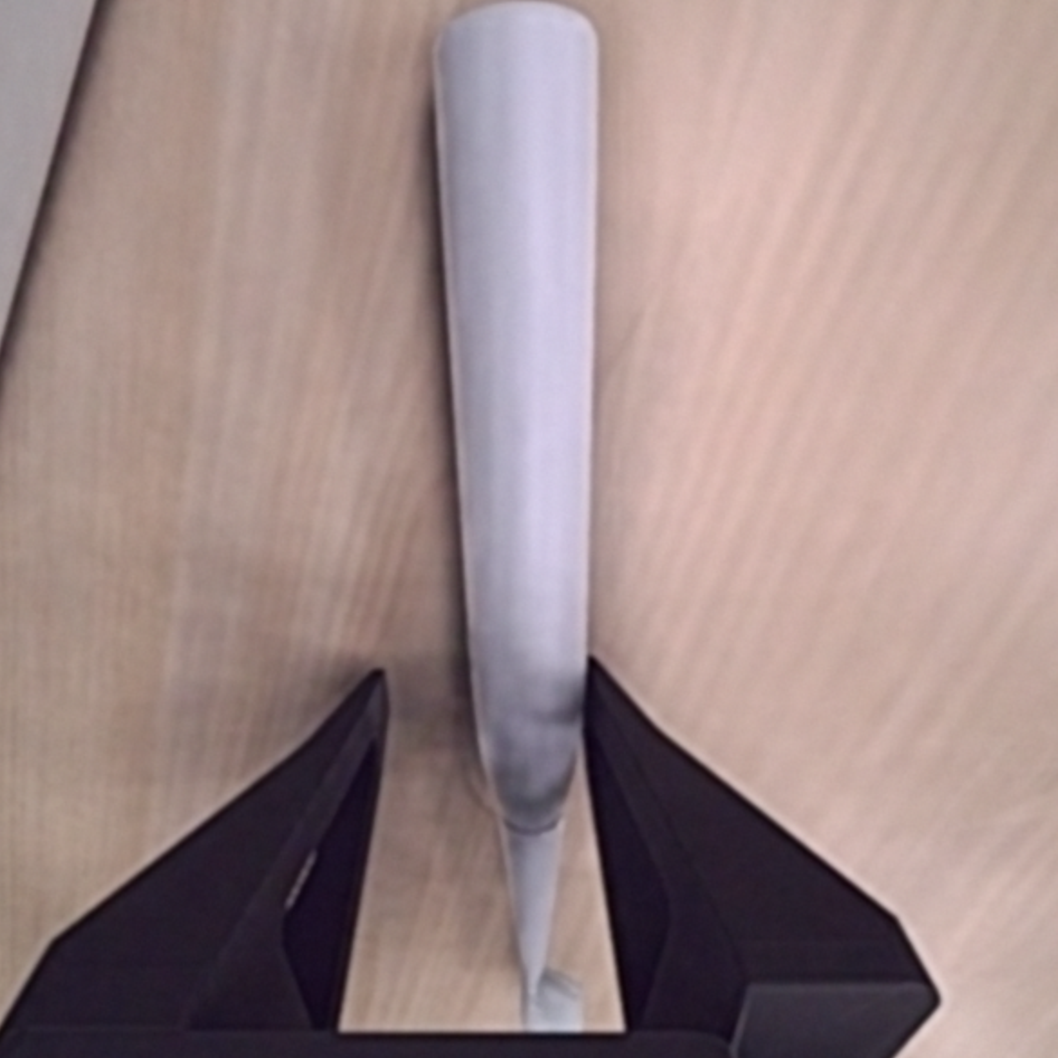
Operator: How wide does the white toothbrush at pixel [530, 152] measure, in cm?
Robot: Approximately 2.3 centimetres.
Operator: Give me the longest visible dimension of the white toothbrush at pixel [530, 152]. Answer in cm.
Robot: 17.9 centimetres or so.
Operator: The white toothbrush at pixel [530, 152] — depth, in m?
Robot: Estimated at 0.077 metres.
